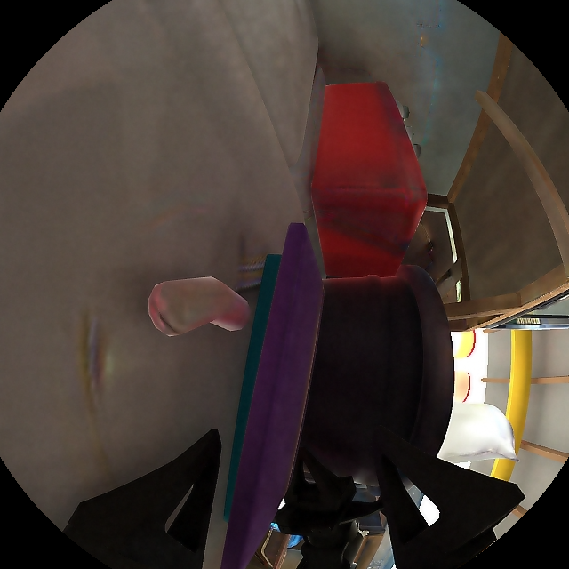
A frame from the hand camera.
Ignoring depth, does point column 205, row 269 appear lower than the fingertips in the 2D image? no
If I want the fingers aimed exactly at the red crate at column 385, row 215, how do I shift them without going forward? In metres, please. right: 0.136 and up: 0.128
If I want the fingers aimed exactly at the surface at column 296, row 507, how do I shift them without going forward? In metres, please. right: 0.007 and down: 0.193
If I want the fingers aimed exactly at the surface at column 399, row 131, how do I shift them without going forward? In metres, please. right: 0.187 and up: 0.286
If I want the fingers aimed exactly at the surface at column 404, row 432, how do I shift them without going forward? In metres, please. right: 0.142 and down: 0.131
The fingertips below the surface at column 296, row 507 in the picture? no
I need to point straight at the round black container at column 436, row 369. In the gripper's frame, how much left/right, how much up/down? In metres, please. right: 0.167 and down: 0.045
